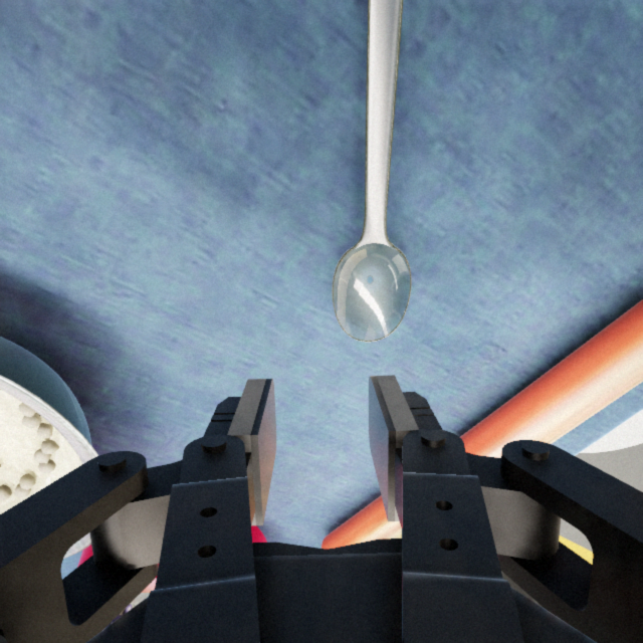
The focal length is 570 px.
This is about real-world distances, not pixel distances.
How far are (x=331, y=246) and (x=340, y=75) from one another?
0.059m

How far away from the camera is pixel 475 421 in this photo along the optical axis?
268 millimetres

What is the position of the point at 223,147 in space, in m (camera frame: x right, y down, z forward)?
(-0.032, -0.056, 0.184)

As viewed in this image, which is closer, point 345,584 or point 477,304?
point 345,584

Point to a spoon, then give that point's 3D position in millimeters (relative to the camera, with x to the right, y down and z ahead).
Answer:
(357, 281), at (13, -15, 216)

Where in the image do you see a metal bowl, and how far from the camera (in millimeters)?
(24, 375), 205 millimeters

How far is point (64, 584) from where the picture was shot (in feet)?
0.345

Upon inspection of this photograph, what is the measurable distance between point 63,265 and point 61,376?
2.25 inches

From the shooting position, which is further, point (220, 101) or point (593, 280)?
point (593, 280)

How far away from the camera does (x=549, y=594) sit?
0.101 m

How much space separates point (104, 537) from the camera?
0.105 m

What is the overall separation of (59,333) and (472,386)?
0.175m

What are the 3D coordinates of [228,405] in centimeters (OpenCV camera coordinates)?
(-2.4, 2.2, 14.7)

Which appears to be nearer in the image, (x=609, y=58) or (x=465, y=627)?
(x=465, y=627)

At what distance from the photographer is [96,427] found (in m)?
0.263

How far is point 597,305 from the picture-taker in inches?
8.99

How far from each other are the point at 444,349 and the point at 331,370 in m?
0.049

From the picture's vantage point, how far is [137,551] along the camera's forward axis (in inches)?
4.22

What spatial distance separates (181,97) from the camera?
175mm
